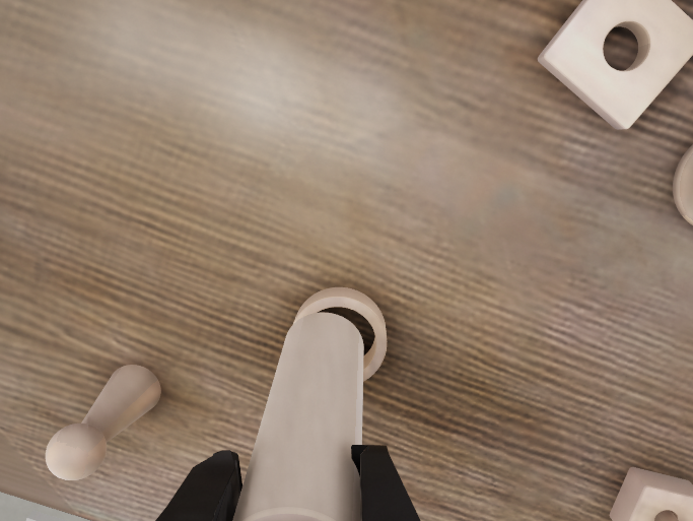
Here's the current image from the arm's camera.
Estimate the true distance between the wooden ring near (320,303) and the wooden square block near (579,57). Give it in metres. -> ~0.136 m
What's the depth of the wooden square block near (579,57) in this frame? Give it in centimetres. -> ~19.8 cm
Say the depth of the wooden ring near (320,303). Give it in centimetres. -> ~21.7 cm
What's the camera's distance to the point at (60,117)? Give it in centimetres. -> ~22.0 cm
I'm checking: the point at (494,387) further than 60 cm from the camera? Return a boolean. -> false
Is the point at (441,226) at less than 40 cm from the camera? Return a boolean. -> true
